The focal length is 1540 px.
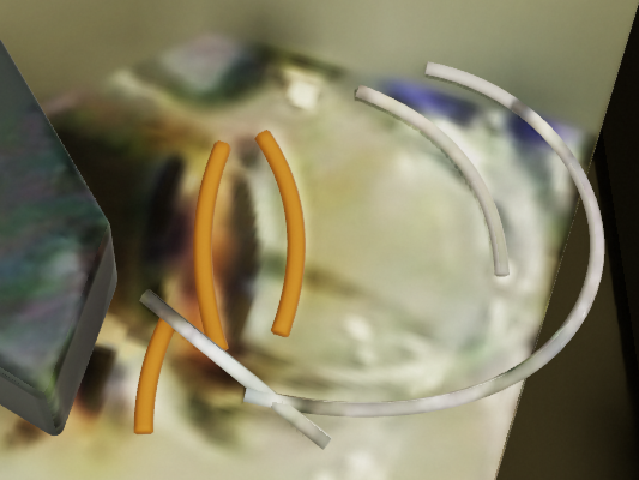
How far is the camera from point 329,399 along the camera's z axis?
1.142ft

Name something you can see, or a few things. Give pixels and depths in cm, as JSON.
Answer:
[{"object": "orange cord", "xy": [294, 253], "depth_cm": 35.9}, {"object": "white cable", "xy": [589, 289], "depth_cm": 36.2}]

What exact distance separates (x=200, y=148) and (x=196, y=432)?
7.2 centimetres

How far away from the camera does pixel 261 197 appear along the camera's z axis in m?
0.368

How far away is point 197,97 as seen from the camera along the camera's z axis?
378mm

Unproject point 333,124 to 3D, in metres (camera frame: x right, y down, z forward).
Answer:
(0.004, -0.028, 0.378)

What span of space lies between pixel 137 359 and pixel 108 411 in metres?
0.014

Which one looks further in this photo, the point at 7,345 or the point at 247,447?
the point at 247,447

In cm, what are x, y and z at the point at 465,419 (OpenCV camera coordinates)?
(3.3, 4.1, 34.8)

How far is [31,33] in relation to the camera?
1.256 feet

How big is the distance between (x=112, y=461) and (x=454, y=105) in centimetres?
12.2

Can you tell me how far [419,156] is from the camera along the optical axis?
0.376 meters

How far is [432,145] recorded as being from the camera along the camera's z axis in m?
0.377

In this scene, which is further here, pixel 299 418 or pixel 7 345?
pixel 299 418

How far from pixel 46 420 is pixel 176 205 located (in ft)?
0.211

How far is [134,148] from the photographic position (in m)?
0.371

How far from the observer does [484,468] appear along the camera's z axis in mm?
344

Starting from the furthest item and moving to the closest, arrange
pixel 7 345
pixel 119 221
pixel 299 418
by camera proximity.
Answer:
pixel 119 221, pixel 299 418, pixel 7 345
